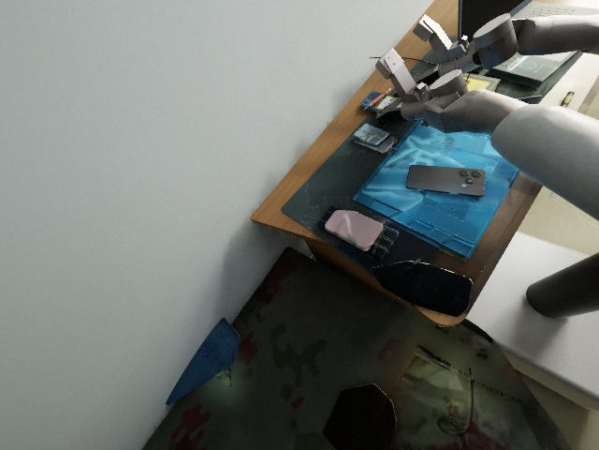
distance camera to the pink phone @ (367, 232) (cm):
55.9
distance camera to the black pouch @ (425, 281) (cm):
48.7
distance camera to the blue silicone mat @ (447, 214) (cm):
55.3
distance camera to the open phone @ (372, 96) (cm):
79.1
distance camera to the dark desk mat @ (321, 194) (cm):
67.7
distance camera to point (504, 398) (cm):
63.5
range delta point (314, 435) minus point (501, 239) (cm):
20.4
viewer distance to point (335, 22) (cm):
74.7
